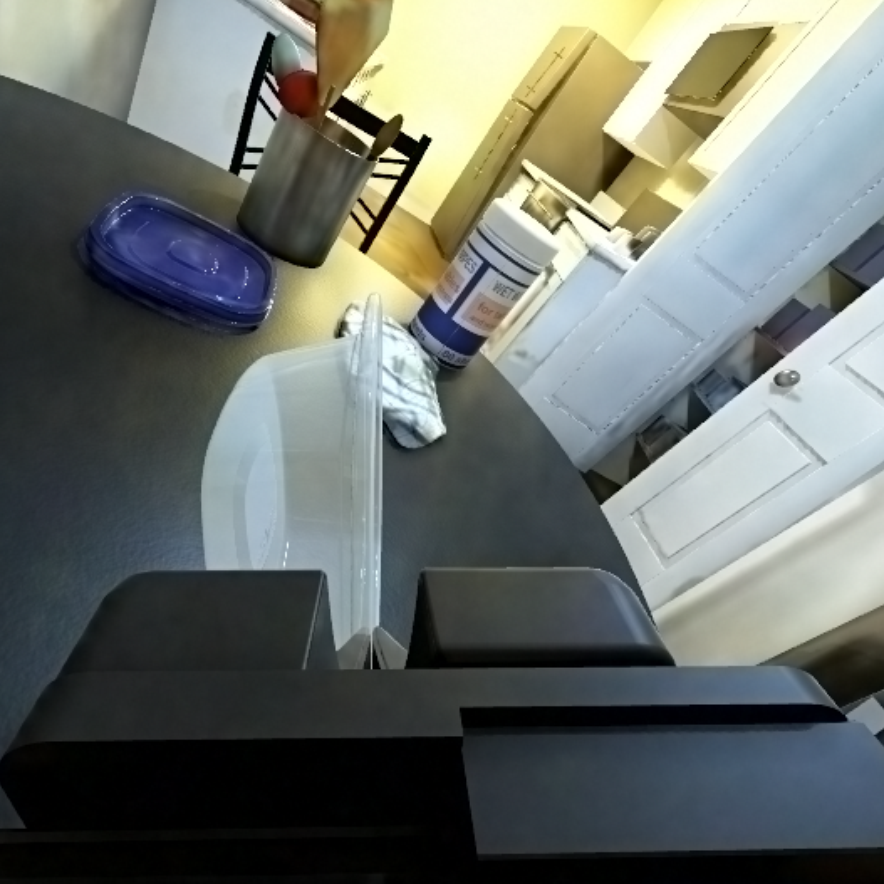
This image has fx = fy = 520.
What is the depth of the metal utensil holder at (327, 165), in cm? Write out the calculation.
Real span ≈ 12.7 cm
Opposite edges: (258, 164), (351, 211)
Apparent span = √((351 - 258)² + (211 - 164)²) = 104 px
Depth = focal length · real span / apparent span = 520 · 12.7 / 104 = 63.5 cm
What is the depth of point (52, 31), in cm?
133.9
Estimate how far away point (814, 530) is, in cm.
147.5
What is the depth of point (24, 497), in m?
0.288
